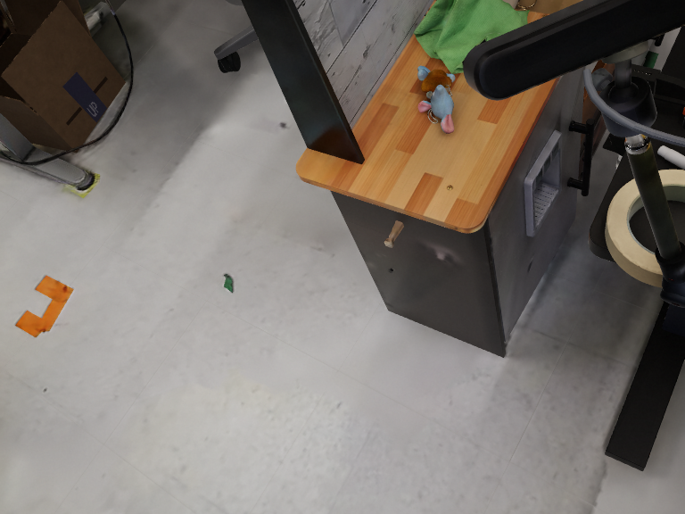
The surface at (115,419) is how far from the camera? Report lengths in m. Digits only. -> 1.52
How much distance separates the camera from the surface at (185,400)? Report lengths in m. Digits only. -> 1.49
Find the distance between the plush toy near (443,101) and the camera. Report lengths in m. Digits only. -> 0.93
